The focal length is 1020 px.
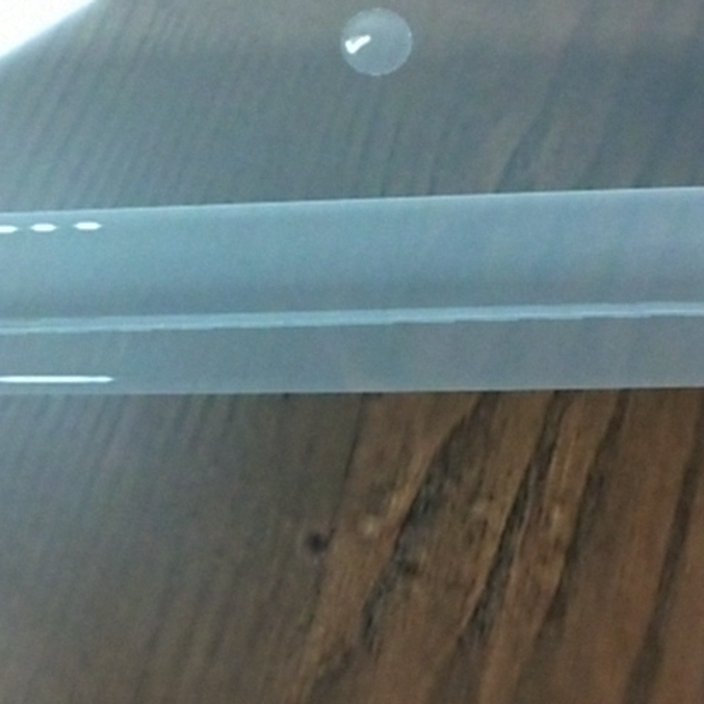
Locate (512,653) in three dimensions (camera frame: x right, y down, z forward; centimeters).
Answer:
(2.9, 5.4, 18.6)

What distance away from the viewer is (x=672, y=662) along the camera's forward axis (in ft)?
0.613

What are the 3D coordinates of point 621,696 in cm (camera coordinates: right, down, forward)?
(4.8, 6.1, 18.4)

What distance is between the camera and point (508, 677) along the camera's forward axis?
185mm

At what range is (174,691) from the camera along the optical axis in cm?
18.2

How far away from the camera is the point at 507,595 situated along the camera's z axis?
19.0cm

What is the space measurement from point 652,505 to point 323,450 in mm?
63

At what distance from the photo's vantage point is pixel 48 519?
19.2 centimetres

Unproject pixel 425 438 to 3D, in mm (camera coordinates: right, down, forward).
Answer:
(14, 17, 200)

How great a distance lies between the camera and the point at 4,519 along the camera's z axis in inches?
7.54

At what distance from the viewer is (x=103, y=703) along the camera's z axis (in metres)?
0.180

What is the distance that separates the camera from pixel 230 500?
194 millimetres

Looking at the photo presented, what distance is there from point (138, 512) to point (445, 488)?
59 mm

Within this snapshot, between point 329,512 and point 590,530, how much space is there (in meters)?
0.049

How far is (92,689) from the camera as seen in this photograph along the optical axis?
7.13 inches

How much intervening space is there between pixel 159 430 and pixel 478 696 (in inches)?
3.03

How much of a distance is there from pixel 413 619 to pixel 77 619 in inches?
2.41
